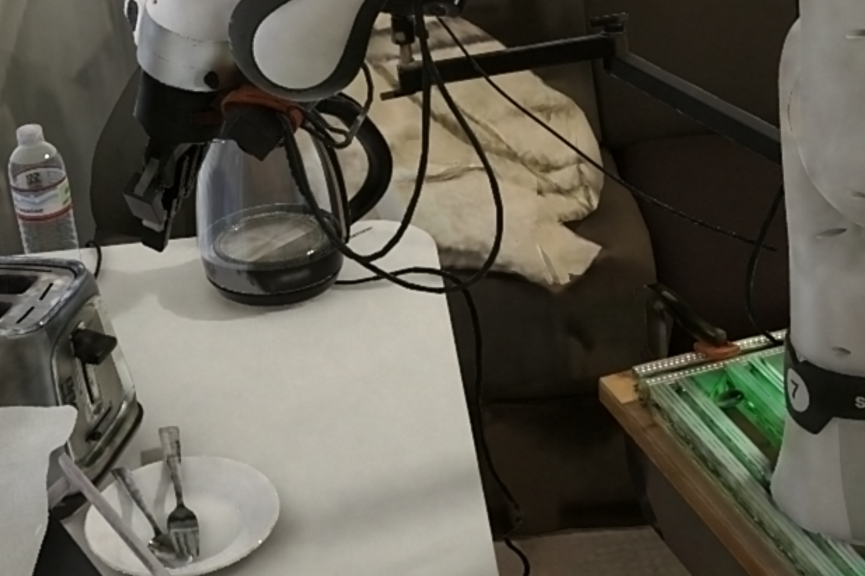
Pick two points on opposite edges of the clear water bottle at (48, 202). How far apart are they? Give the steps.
Actual size ≈ 6.2 cm
Opposite edges: (15, 209), (69, 198)
Apparent size = √((69 - 15)² + (209 - 198)²) = 55 px
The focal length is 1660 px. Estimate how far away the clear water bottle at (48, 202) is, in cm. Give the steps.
Depth = focal length · actual size / apparent size = 1660 · 6.2 / 55 = 187.1 cm
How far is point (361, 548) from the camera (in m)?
1.40
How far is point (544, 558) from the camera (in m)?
2.51
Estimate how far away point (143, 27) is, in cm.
130.8
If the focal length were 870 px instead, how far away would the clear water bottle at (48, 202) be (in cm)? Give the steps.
Depth = focal length · actual size / apparent size = 870 · 6.2 / 55 = 98.1 cm
